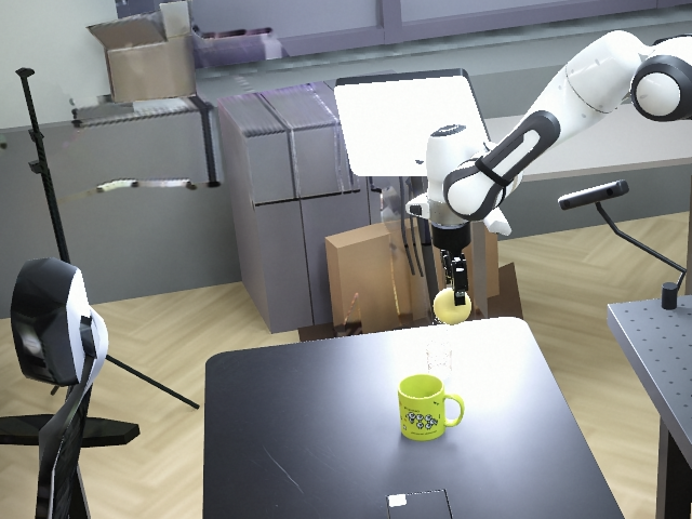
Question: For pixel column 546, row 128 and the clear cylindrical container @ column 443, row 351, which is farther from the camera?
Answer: the clear cylindrical container @ column 443, row 351

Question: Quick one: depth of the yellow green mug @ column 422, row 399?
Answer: around 2.07 metres

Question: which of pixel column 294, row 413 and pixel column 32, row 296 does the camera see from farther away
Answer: pixel column 294, row 413

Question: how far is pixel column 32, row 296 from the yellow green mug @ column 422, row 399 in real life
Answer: around 0.70 metres

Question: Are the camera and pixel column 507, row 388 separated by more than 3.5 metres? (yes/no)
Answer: no

